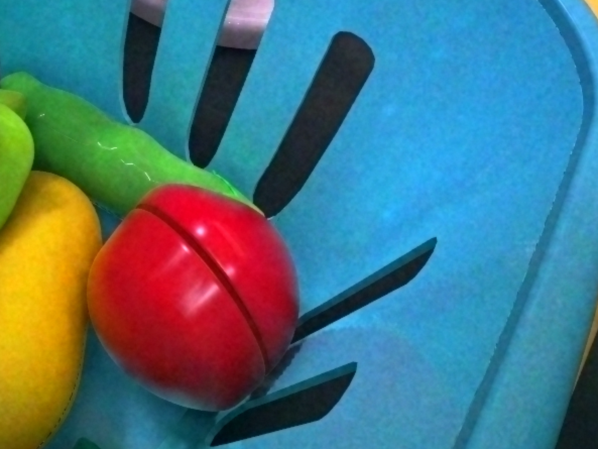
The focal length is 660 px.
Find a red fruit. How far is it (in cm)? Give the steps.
Position in the image: (172, 332)
Edges: (103, 245), (236, 404)
Size in pixels = √((236 − 103)² + (404 − 245)²) = 207 px
Real size ≈ 5.0 cm
Depth = focal length × real size ÷ size in pixels = 660 × 5.0 ÷ 207 = 15.9 cm
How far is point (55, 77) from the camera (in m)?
0.22
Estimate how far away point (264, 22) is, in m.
0.27
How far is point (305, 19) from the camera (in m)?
0.17
